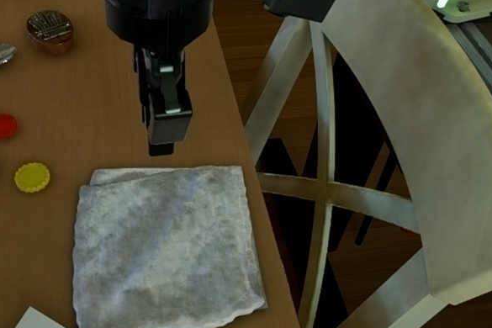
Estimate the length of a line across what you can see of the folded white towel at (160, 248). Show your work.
True span ≈ 15.9 cm
Endpoints: (73, 262), (253, 234)
Span in the image = √((253 − 73)² + (262 − 234)²) = 182 px
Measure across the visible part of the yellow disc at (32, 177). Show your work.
True span ≈ 3.2 cm
Endpoints: (15, 181), (49, 174)
Span in the image = √((49 − 15)² + (181 − 174)²) = 35 px
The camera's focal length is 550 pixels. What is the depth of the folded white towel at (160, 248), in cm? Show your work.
Depth = focal length × true span / span in the image = 550 × 15.9 / 182 = 48.0 cm
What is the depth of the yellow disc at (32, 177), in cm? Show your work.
Depth = focal length × true span / span in the image = 550 × 3.2 / 35 = 50.3 cm
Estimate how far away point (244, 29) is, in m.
1.90
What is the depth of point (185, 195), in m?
0.52
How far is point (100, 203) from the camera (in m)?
0.51
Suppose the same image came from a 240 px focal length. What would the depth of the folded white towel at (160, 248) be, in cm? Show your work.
Depth = focal length × true span / span in the image = 240 × 15.9 / 182 = 21.0 cm
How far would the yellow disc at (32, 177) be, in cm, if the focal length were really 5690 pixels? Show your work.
Depth = focal length × true span / span in the image = 5690 × 3.2 / 35 = 520.2 cm
